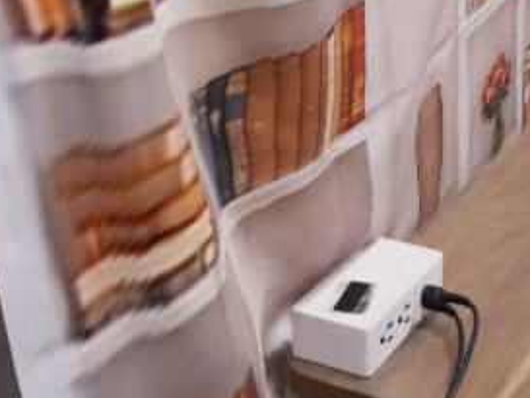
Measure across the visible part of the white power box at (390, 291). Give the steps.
Actual size ≈ 15.3 cm
Endpoints: (298, 359), (442, 255)
Size in the image = √((442 − 298)² + (359 − 255)²) = 178 px
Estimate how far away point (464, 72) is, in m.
1.072
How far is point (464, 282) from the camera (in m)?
0.938
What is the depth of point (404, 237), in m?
1.003
